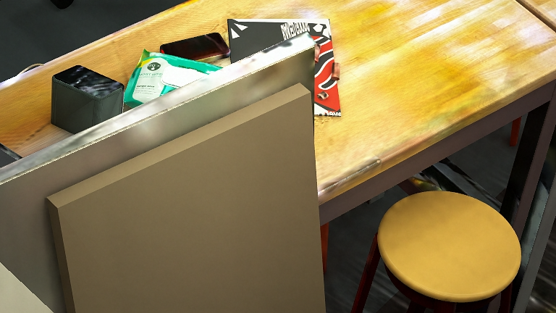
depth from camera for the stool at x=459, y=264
3.60m.
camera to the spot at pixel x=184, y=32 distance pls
3.58m.
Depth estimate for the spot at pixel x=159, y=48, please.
3.53m.
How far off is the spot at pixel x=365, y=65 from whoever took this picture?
3.56m.
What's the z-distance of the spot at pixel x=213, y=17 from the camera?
3.62m.
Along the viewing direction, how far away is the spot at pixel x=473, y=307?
3.61m.
